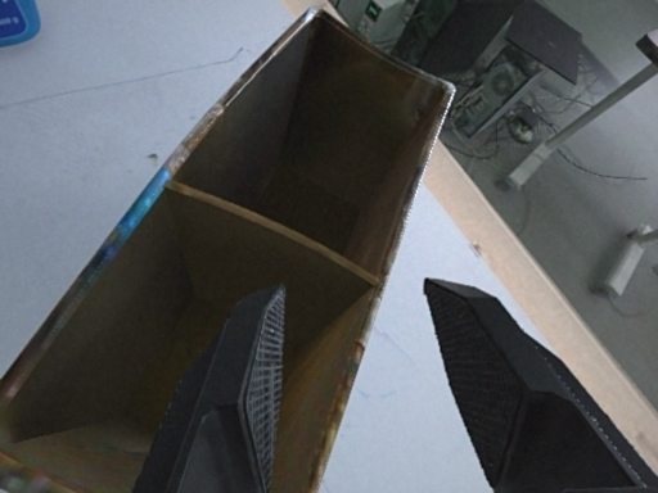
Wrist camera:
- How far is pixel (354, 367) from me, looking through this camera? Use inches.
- Approx. 5 inches
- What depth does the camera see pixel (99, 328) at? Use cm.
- Approx. 14 centimetres
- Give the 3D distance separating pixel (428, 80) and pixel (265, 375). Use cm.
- Approx. 22 centimetres
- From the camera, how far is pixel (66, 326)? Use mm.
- Approx. 113 millimetres
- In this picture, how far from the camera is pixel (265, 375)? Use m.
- Approx. 0.07 metres
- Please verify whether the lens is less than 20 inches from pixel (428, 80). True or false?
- True
